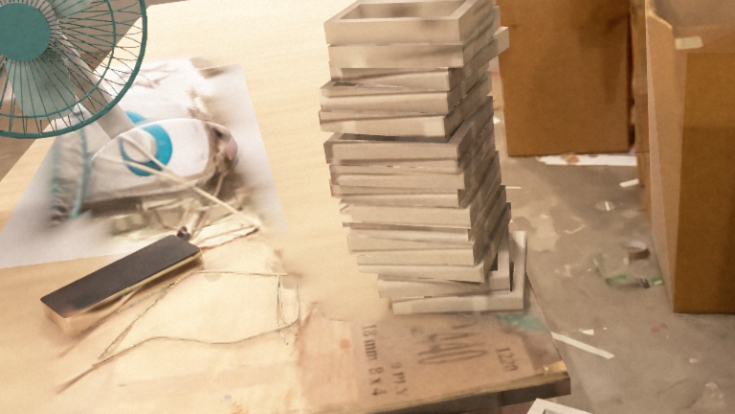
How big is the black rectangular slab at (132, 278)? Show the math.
Real size ≈ 16.4 cm
Edge pixels: (50, 320), (198, 246)
Size in the image = √((198 - 50)² + (320 - 246)²) = 165 px
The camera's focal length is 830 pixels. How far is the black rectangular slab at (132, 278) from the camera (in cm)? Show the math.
Distance from the camera = focal length × real size / size in the image = 830 × 16.4 / 165 = 82.5 cm
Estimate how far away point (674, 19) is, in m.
2.05
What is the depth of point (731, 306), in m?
2.12
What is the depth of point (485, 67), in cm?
76.9
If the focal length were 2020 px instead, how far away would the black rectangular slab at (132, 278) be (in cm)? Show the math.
Distance from the camera = focal length × real size / size in the image = 2020 × 16.4 / 165 = 200.8 cm
